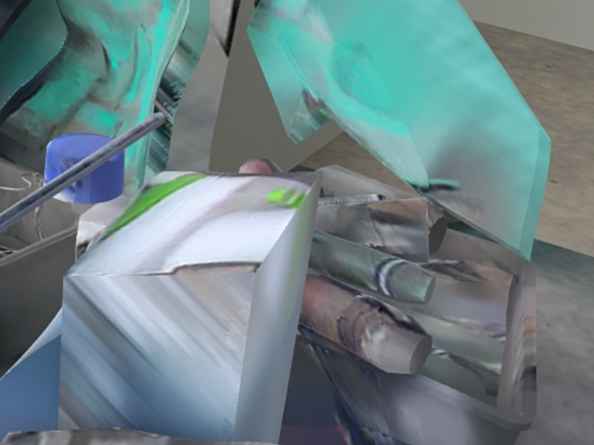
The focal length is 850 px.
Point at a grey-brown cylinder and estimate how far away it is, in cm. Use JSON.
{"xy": [380, 344], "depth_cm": 49.7}
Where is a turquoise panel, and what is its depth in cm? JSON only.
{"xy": [429, 91], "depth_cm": 66.0}
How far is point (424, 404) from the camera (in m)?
0.509
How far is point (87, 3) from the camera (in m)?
0.723
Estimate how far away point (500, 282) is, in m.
0.657
